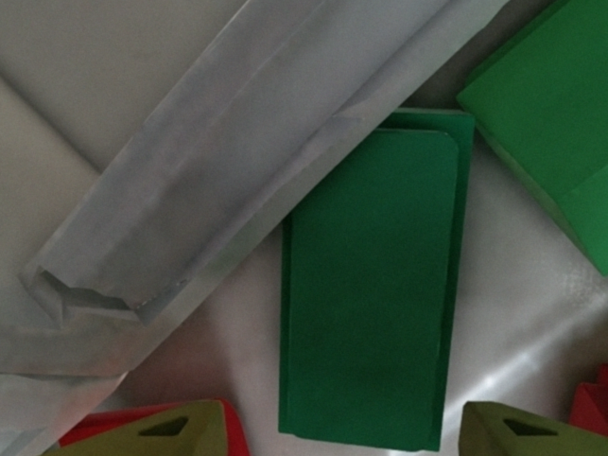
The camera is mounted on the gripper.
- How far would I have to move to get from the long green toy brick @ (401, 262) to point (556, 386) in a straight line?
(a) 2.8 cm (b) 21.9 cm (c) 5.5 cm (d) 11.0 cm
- c
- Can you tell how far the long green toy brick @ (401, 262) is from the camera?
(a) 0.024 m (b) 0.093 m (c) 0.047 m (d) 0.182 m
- b
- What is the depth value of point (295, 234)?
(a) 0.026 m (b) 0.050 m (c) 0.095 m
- c
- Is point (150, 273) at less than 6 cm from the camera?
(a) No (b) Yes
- a
